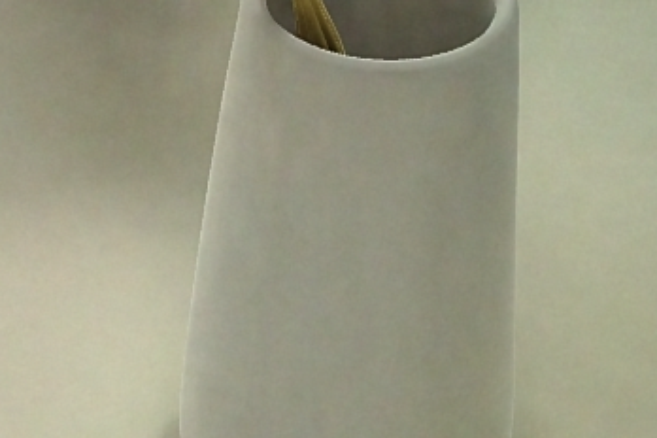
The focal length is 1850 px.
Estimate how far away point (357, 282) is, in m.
0.385
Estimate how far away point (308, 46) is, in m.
0.357
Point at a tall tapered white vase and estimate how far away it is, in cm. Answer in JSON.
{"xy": [321, 386], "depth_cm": 40.4}
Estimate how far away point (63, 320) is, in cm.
50.1
